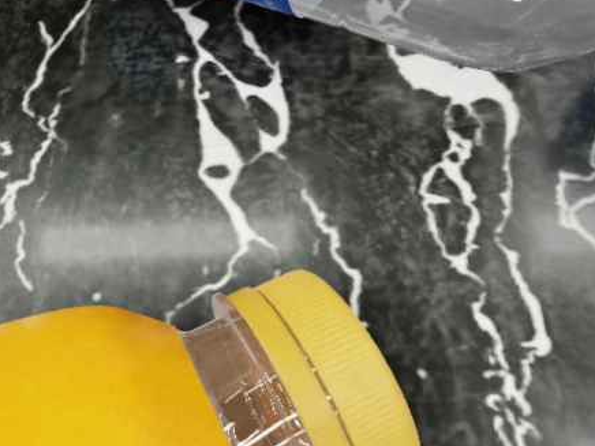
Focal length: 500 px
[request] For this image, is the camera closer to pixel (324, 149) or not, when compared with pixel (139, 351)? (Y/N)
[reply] N
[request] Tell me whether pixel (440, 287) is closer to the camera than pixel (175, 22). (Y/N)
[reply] Y
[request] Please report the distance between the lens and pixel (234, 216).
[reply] Maybe 123 millimetres.
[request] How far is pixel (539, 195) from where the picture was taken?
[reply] About 124 millimetres.
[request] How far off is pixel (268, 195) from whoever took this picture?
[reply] Approximately 125 millimetres.
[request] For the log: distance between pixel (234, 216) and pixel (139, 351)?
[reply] ~60 millimetres
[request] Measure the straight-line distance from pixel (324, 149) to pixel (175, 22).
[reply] It's about 61 millimetres.
